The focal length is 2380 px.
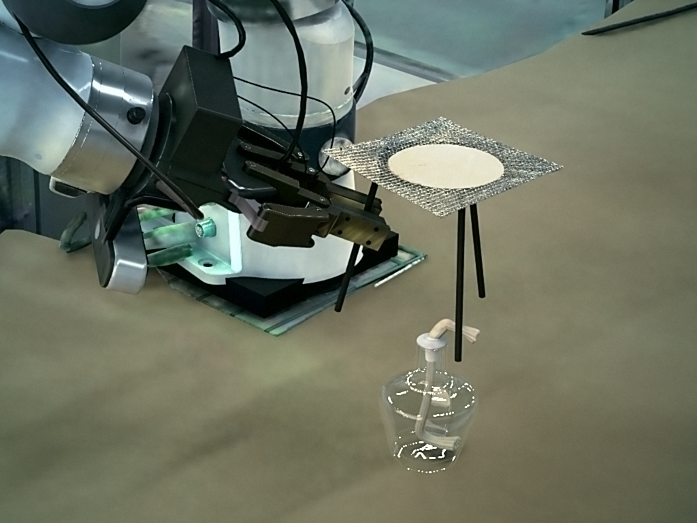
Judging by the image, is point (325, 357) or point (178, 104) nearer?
point (178, 104)

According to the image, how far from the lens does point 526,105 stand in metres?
2.420

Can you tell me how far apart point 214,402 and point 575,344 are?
31.7 centimetres

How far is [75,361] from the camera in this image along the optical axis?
1.916 meters

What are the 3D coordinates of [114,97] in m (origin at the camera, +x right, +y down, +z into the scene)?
(-0.158, -0.111, 1.608)

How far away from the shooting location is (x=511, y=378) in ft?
6.304

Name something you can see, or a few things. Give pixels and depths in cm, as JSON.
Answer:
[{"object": "wire gauze", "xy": [444, 163], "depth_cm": 169.6}, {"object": "clear glass alcohol lamp", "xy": [438, 415], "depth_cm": 175.2}, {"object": "black tripod", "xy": [458, 316], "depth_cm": 169.8}]

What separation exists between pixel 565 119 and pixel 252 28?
562 millimetres

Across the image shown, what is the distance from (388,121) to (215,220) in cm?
40.0

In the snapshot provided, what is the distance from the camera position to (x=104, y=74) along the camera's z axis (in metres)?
1.614

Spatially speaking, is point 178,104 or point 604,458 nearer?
point 178,104

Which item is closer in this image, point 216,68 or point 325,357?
point 216,68

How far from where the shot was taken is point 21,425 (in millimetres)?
1826

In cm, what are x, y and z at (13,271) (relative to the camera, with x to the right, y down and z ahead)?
(-28.9, 0.9, 205.1)

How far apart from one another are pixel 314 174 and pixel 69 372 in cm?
31.4

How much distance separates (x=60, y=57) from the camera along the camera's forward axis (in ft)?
5.278

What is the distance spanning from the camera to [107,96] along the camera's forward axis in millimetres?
1606

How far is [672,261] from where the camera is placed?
6.957 ft
